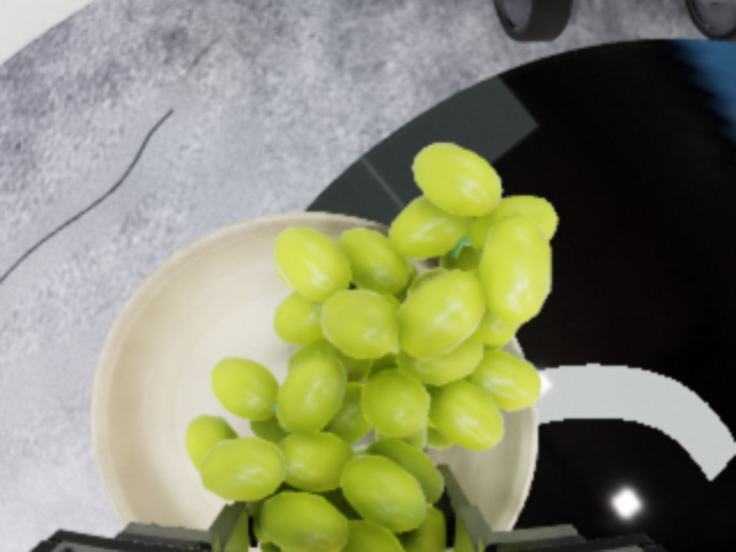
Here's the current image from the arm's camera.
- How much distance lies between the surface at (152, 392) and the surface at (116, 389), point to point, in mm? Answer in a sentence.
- It comes to 22 mm.
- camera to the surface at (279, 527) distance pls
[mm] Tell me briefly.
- Approximately 136 mm.
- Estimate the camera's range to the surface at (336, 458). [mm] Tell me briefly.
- Close to 154 mm.
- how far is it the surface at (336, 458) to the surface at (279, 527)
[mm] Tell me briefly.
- Best guess: 29 mm.
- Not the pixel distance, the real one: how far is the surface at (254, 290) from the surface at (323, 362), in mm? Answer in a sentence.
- My estimate is 86 mm.
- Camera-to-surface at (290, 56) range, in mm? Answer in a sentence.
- The surface at (290, 56) sits about 602 mm away.
